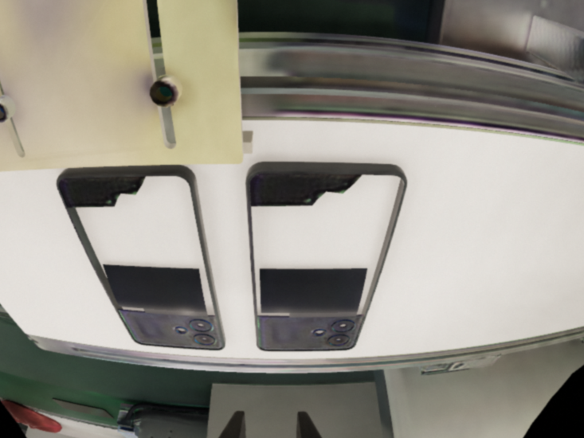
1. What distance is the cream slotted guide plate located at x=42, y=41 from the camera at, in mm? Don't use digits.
one hundred six millimetres
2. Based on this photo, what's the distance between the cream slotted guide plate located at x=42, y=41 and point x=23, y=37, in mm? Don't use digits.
ten millimetres
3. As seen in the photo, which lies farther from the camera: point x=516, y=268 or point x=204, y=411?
point x=204, y=411
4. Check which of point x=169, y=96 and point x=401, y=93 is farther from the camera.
point x=401, y=93
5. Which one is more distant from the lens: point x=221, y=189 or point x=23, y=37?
point x=221, y=189
